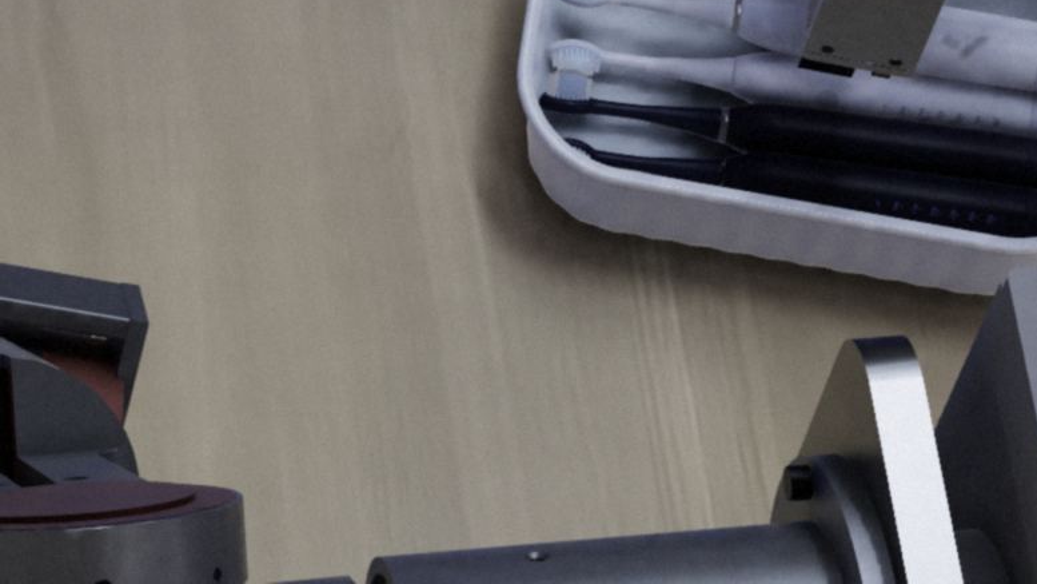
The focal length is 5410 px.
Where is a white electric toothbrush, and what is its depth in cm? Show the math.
Pixel: (970, 58)
Opposite edges: (987, 84), (996, 25)
Size in the image = sqrt((996 - 987)**2 + (84 - 25)**2) = 60 px
Physical size ~ 2.4 cm
Depth = focal length * physical size / size in the image = 5410 * 2.4 / 60 = 216.4 cm
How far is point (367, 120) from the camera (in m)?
2.192
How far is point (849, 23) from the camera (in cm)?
204.9
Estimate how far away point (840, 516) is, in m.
1.469
